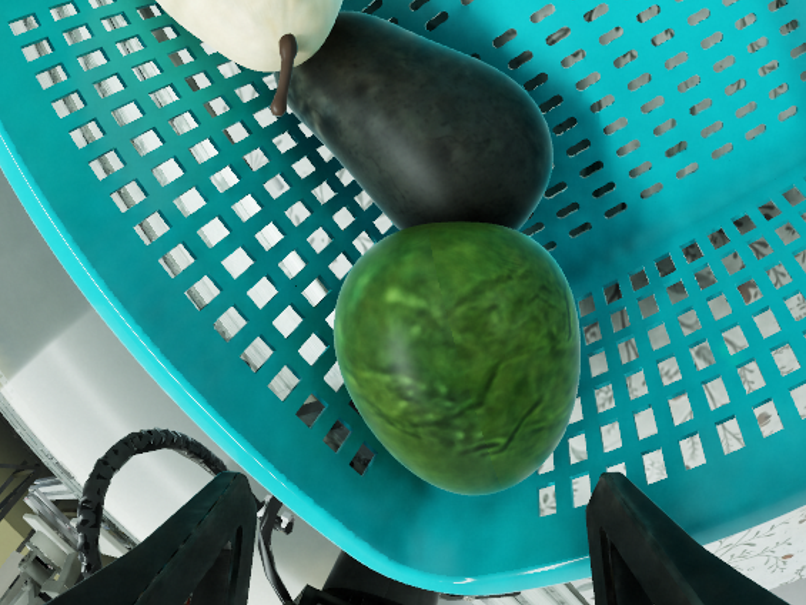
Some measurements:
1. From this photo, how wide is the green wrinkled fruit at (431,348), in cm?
5.6 cm.
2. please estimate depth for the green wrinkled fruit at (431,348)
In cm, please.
9.2 cm.
